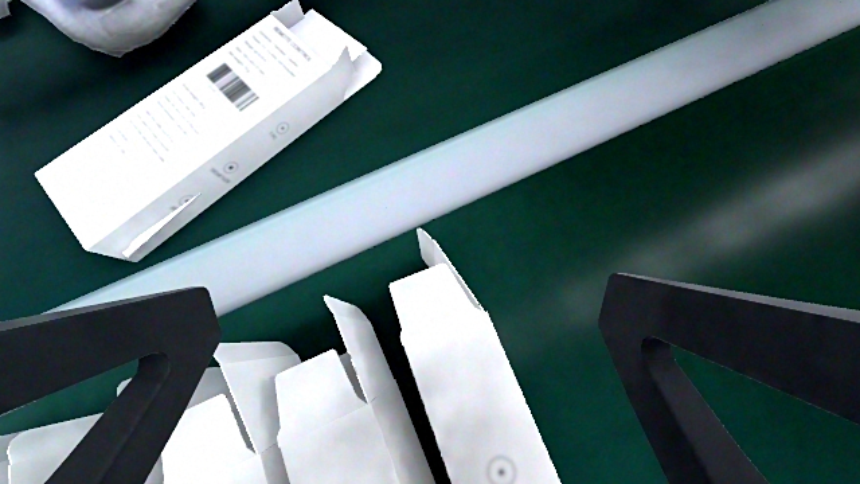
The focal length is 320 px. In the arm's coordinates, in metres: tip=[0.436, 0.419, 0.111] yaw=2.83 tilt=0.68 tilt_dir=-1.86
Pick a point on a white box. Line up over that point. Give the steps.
White box: pixel (453, 334)
Going straight down, the gripper lands at: (417, 315)
Offset right in the image ≈ 0.012 m
Offset up in the image ≈ -0.007 m
Image right, in the arm's axes = (cos(yaw), sin(yaw)) = (cos(2.83), sin(2.83)) = (-0.952, 0.307)
Image up, in the arm's axes = (-sin(yaw), cos(yaw)) = (-0.307, -0.952)
Move = offset right × image right + offset up × image up = 0.012 × (-0.952, 0.307) + (-0.007) × (-0.307, -0.952) = (-0.009, 0.010) m
Goal = tip + move = (0.436, 0.419) + (-0.009, 0.010) = (0.427, 0.429) m
Length of the move = √((-0.009)² + 0.010²) = 0.013 m
Already lined up (within 0.02 m)? 0.013 < 0.02, so yes
